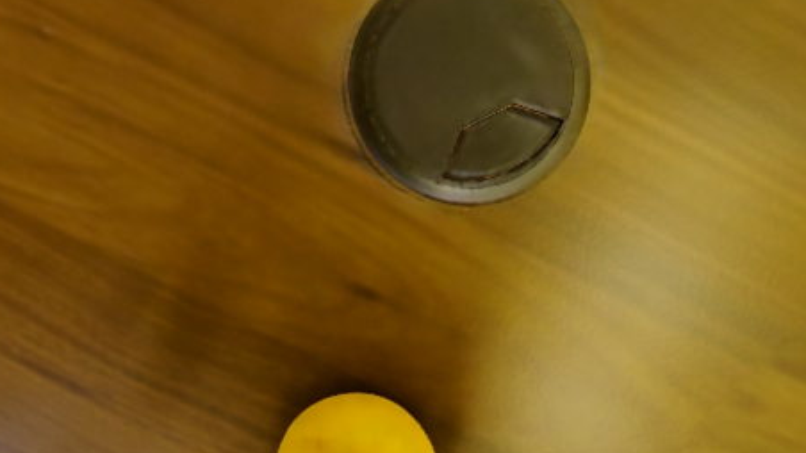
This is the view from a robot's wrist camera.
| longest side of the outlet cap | 34 millimetres |
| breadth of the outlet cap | 17 millimetres |
